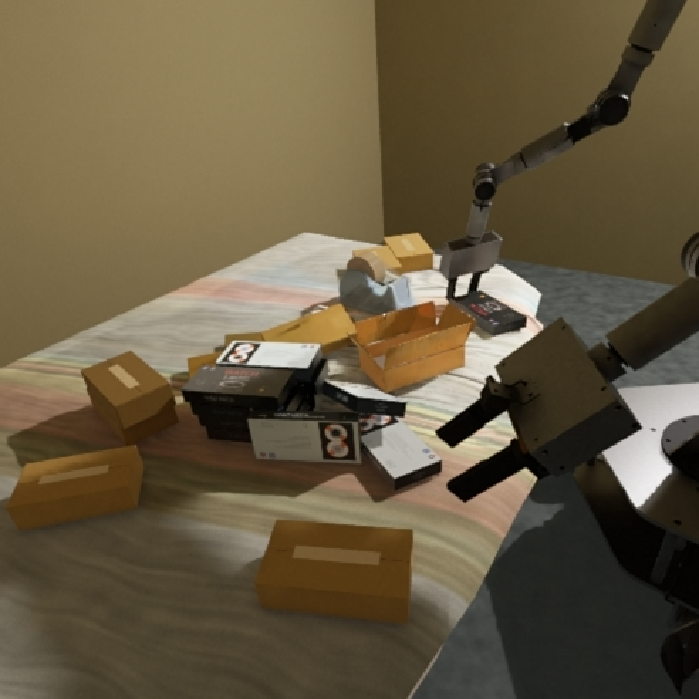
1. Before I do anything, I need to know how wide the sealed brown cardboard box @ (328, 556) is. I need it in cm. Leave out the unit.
12.5
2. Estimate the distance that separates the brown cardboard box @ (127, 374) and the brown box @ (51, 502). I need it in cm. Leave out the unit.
31.8
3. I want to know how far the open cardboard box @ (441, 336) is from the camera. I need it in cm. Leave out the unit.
114.0
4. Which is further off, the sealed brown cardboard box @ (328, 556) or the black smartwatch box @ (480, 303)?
black smartwatch box
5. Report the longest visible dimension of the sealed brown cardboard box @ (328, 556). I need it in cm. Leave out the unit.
20.5
